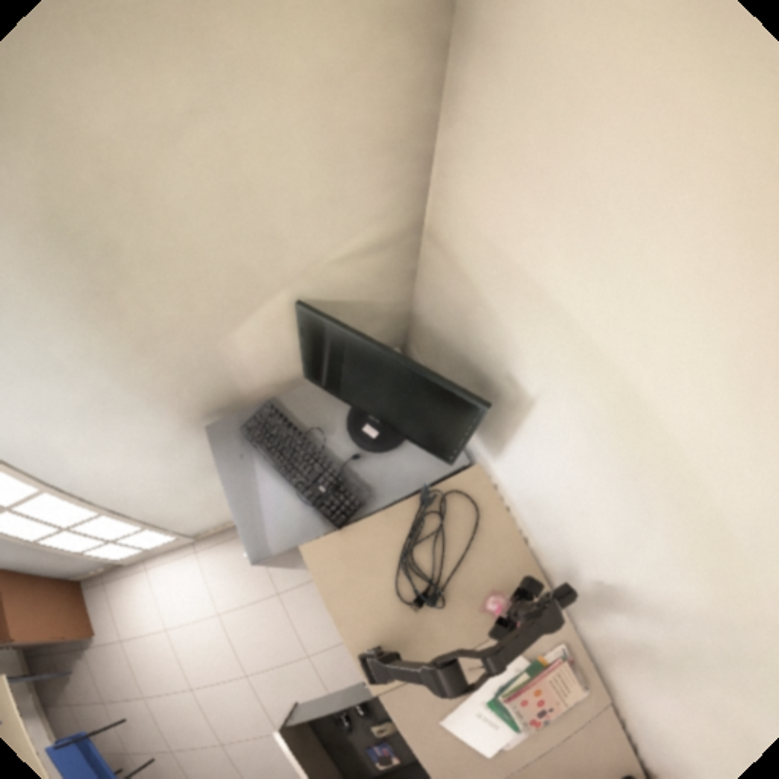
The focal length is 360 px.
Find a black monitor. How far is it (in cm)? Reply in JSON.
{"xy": [375, 396], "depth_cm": 93.8}
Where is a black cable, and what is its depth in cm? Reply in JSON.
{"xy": [422, 595], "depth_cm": 81.5}
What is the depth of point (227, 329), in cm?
81.9
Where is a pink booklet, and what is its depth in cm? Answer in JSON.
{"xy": [556, 691], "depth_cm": 68.3}
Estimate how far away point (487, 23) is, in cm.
34.7
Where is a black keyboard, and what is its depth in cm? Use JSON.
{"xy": [288, 457], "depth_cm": 101.5}
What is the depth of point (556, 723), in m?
0.652
